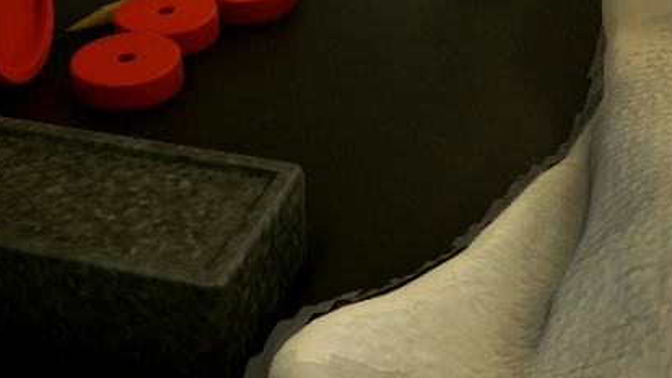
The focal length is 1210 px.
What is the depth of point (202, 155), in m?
0.287
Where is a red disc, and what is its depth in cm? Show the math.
Position in the image: (109, 75)
Edge pixels: (71, 71), (183, 71)
Apparent size = 183 - 71 = 112 px
True size ≈ 3.4 cm
Distance from the camera = focal length · true size / apparent size = 1210 · 3.4 / 112 = 36.7 cm
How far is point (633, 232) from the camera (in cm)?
23.8
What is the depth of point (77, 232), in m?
0.267
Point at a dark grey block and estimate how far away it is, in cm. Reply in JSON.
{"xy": [116, 219], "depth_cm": 27.0}
